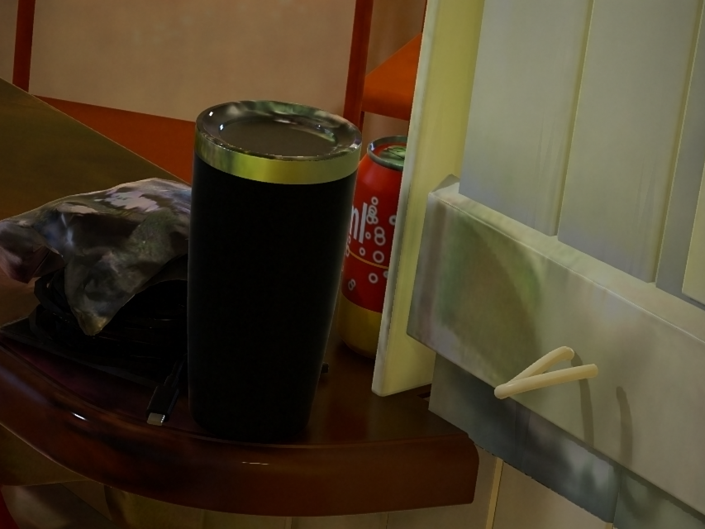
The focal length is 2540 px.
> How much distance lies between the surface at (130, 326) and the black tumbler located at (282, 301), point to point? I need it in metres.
roughly 0.11 m
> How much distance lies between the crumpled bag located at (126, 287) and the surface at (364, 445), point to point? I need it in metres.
roughly 0.16 m
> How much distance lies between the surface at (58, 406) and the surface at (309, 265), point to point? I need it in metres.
roughly 0.18 m
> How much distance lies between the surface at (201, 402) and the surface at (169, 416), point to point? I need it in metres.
roughly 0.03 m
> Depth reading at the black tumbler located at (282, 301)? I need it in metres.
roughly 1.35 m
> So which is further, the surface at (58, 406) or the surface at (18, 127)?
the surface at (18, 127)
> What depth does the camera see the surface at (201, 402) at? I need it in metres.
roughly 1.39 m
